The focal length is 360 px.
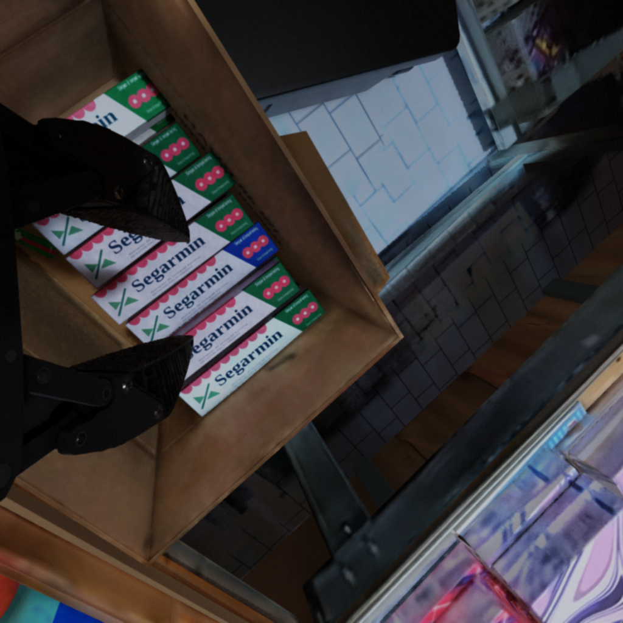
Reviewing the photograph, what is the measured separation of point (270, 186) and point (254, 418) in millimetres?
230

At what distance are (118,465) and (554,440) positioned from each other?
51.4cm

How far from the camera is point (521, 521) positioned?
424 mm

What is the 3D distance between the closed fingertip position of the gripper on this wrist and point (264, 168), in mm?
163

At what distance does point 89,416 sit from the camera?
0.111 meters

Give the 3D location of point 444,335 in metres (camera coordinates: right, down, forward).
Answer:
(0.517, 0.093, 1.411)

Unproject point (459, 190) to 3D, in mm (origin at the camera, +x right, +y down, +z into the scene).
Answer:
(518, -422, 1268)

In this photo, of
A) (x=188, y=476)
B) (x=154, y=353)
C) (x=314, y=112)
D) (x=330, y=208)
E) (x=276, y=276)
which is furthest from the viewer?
(x=314, y=112)

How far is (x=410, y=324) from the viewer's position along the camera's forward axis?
1346 mm

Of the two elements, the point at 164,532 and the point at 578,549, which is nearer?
the point at 164,532

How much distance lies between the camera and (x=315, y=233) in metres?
0.332

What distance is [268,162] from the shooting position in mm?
300

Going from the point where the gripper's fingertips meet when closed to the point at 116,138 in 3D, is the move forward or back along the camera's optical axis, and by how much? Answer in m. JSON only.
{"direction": "back", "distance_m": 0.078}

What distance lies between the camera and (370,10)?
764 mm

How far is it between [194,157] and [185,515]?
0.380m

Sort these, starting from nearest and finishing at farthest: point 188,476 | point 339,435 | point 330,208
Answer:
1. point 330,208
2. point 188,476
3. point 339,435

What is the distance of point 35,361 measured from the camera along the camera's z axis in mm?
90

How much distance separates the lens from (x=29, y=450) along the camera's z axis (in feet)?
0.305

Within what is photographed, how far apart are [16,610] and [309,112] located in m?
1.126

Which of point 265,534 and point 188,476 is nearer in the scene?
point 188,476

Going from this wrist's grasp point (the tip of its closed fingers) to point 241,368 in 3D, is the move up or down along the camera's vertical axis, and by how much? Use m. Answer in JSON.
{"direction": "down", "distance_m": 0.081}

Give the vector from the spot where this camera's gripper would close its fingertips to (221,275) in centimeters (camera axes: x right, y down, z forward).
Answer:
(-4.1, -3.2, 24.1)

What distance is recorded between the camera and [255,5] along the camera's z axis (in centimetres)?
69.6

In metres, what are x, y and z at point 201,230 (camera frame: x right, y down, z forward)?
(-0.127, -0.094, 0.420)

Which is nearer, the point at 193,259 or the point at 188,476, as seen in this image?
the point at 188,476

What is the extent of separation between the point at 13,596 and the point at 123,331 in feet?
1.188

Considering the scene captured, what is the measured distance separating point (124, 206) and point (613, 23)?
1.581m
